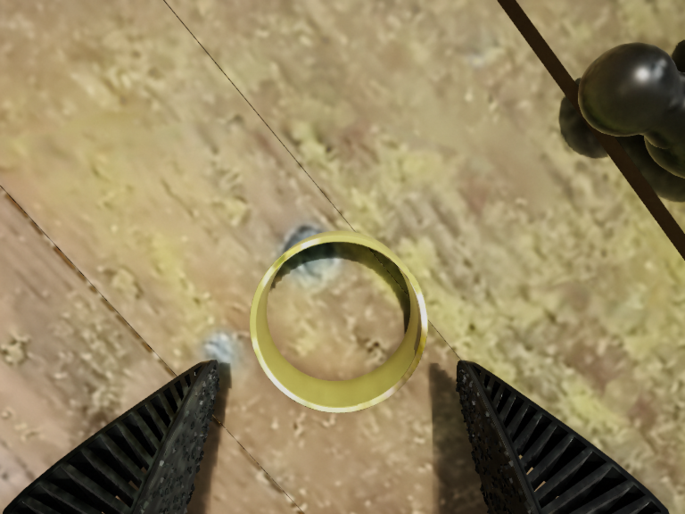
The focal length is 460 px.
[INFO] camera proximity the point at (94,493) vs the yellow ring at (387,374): The point at (94,493)
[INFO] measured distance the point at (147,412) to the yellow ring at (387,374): 0.07 m
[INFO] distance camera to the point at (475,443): 0.12 m
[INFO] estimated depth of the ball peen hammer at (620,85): 0.12 m
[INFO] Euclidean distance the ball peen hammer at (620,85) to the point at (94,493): 0.16 m
